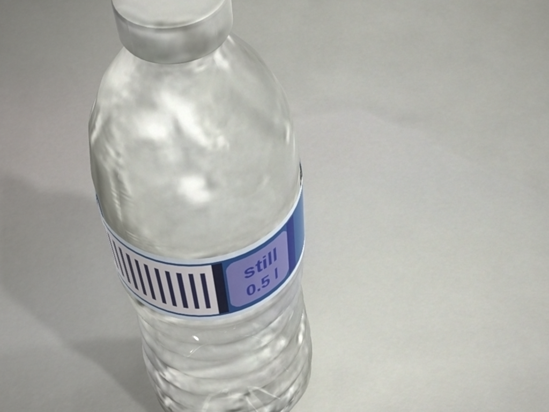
Given pixel (157, 301) and pixel (211, 46), the farther one from the lens is pixel (157, 301).
Measured from the camera, pixel (300, 223) is 29.3cm away.
From pixel (300, 223) to pixel (212, 15) it is 8.5cm.
Comparing how far pixel (212, 15) and pixel (144, 260) are from the camera, the farther is pixel (144, 260).
Measured from the camera, pixel (139, 17) is 22.9cm away.
Relative to the camera, pixel (206, 318) sits at a depth of 29.1cm.
The 3D distance between pixel (211, 46) and pixel (139, 17) comes to 1.9cm.
Going straight from pixel (157, 301) to pixel (144, 260) covers 2.0cm.
